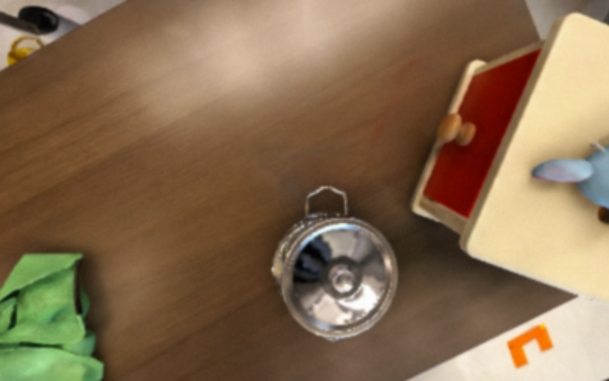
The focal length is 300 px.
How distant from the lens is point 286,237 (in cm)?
26.2

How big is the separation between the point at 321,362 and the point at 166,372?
0.518 ft

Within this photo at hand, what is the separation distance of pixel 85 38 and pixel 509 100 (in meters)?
0.341

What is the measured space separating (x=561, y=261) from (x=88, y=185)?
0.375 m

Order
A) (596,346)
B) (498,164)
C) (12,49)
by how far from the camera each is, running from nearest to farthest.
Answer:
(498,164) → (12,49) → (596,346)

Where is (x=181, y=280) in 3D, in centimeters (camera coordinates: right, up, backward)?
(-11.8, -8.5, -30.7)

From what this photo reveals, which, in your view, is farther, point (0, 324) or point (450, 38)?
point (0, 324)

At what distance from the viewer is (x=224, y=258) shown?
0.989 ft

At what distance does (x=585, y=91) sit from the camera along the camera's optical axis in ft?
0.511

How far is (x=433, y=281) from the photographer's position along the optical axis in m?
0.301

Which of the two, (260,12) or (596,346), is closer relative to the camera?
(260,12)

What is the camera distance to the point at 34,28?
0.384 meters

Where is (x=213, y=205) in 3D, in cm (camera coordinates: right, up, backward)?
(-8.4, -1.2, -29.1)

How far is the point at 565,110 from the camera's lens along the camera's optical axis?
158 millimetres

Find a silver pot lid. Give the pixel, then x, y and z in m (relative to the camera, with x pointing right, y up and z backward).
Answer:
(333, 255), at (0.025, -0.052, -0.249)

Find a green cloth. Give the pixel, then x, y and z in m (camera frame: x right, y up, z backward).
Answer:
(49, 372), at (-0.229, -0.162, -0.300)

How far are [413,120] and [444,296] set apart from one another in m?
0.180

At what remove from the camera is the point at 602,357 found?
1099 mm

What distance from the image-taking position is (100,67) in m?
0.267
